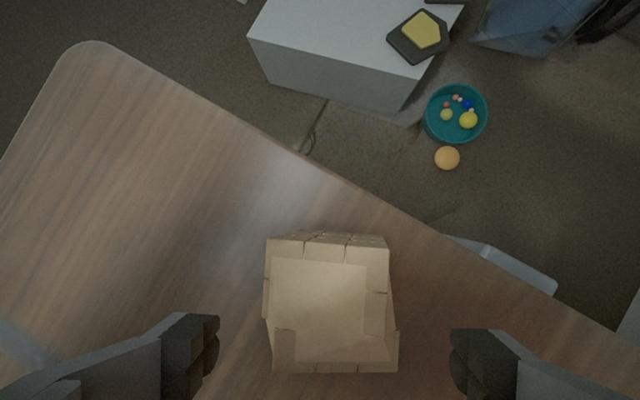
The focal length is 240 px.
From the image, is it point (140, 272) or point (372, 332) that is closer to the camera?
point (372, 332)

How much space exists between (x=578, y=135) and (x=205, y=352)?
4.758ft

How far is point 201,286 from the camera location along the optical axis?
0.167m

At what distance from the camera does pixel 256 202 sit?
6.58 inches

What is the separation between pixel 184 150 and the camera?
17.1 centimetres

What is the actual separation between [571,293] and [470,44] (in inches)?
42.95

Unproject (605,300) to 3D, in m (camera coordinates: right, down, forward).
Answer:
(1.127, 0.397, 0.962)

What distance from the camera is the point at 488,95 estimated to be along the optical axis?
3.318 ft

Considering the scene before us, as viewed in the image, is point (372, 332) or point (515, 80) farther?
point (515, 80)

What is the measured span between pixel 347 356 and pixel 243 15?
4.468 ft

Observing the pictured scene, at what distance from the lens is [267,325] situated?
0.109 metres

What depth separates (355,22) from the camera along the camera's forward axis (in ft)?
2.466

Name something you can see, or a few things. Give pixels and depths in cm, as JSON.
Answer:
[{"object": "teal tub", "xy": [456, 134], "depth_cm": 101.0}, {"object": "beige cube", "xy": [321, 299], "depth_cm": 10.2}]

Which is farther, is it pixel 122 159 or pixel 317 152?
pixel 317 152

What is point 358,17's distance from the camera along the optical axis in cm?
75.2

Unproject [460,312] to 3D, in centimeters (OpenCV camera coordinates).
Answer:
(9.1, 7.3, 15.8)

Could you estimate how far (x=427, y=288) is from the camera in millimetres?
159

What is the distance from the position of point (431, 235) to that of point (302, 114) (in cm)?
98.4
